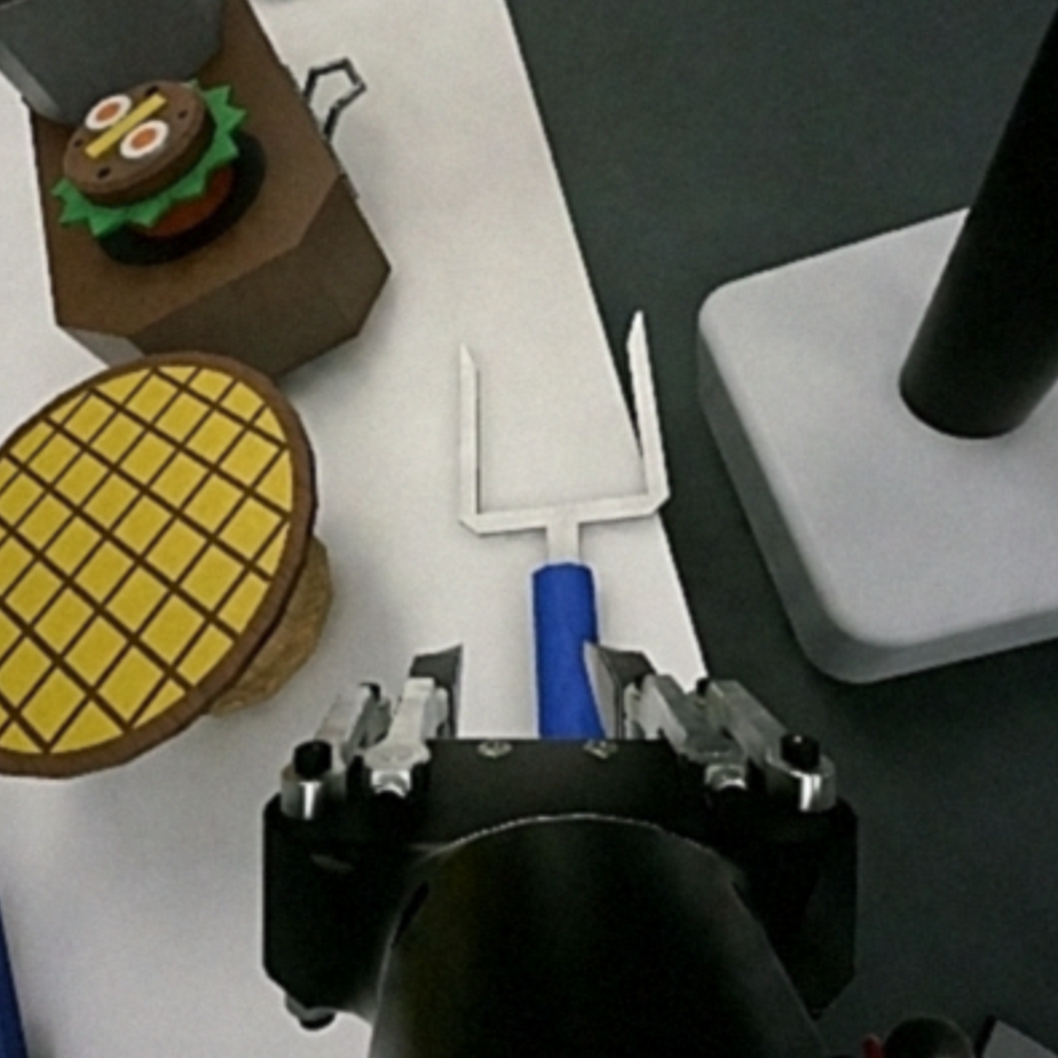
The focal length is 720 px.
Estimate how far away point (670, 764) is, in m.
0.13
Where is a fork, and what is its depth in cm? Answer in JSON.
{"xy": [555, 606], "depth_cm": 27.6}
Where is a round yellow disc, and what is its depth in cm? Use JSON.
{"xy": [121, 494], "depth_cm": 26.9}
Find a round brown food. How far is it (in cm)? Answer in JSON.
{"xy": [113, 151], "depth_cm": 34.2}
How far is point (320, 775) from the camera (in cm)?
11.1
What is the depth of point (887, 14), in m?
1.44
